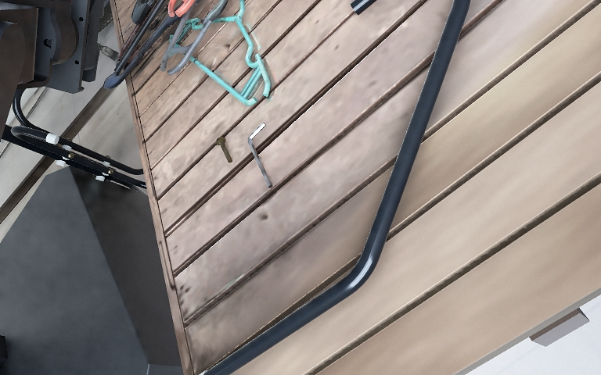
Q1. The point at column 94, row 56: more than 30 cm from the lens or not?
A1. yep

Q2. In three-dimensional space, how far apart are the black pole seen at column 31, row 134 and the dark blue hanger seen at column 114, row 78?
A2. 17 cm

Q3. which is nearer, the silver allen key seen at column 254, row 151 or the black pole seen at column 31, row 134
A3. the silver allen key

